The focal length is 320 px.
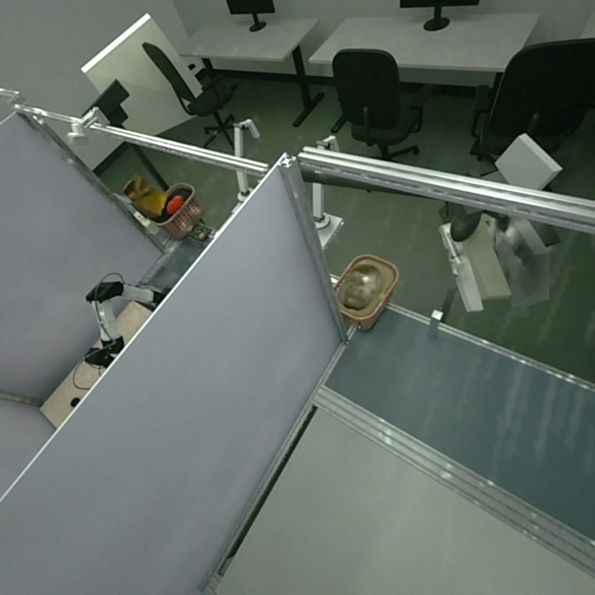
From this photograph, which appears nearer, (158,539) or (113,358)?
(158,539)

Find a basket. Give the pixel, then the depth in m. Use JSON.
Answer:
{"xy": [171, 225], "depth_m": 1.898}

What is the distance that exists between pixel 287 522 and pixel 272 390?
0.521m

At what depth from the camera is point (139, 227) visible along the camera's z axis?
5.883ft

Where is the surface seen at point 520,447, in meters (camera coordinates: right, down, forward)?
(0.760, 0.511, 1.092)

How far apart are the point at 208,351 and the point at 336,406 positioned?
783 millimetres

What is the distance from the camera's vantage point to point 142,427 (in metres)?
0.605

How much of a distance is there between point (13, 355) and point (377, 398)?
170.4cm

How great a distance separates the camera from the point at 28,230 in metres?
1.398

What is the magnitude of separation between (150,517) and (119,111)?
230.8cm

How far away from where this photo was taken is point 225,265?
630 mm

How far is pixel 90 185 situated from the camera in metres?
1.527

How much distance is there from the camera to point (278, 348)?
96.0 cm

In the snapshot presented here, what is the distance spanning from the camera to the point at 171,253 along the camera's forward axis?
198.5cm

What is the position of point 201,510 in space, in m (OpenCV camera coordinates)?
(-0.280, 0.621, 0.936)

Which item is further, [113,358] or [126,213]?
[126,213]

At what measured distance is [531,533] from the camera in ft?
3.247

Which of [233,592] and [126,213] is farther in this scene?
[126,213]
